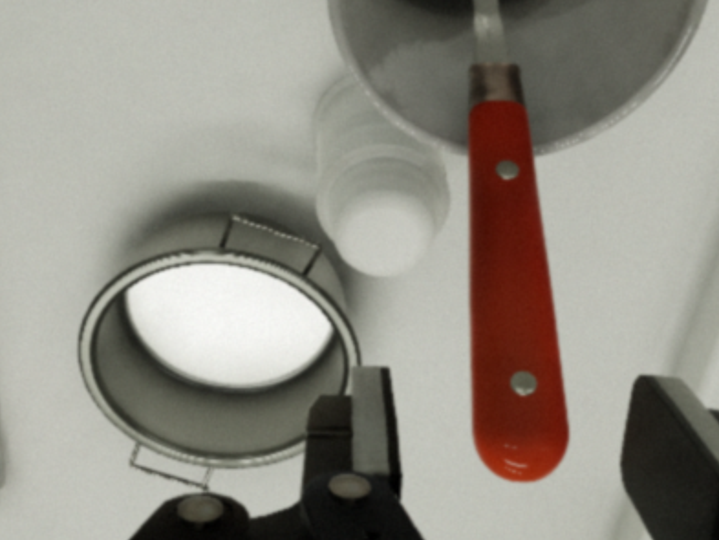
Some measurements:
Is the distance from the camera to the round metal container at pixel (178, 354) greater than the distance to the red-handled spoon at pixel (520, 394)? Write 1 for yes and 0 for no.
1

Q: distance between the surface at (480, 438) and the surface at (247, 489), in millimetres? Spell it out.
two hundred sixty-six millimetres

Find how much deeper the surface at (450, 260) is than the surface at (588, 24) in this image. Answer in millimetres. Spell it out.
one hundred three millimetres

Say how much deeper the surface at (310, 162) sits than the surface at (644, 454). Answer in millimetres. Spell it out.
one hundred seventy-four millimetres

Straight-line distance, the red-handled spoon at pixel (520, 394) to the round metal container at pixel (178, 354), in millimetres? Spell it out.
two hundred twenty-four millimetres

